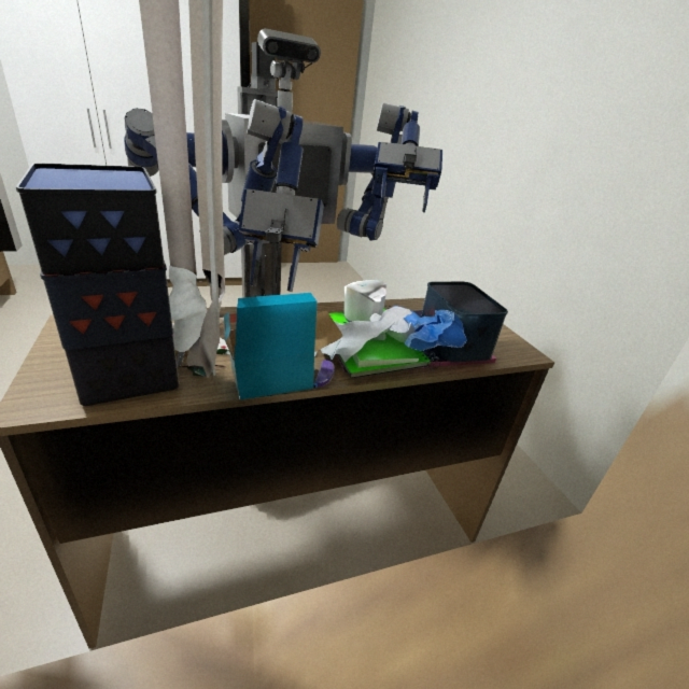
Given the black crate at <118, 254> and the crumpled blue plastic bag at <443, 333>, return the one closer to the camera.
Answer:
The black crate.
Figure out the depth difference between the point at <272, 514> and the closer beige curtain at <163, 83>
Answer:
83.7 centimeters.
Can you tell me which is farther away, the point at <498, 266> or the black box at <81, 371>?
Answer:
The point at <498, 266>.
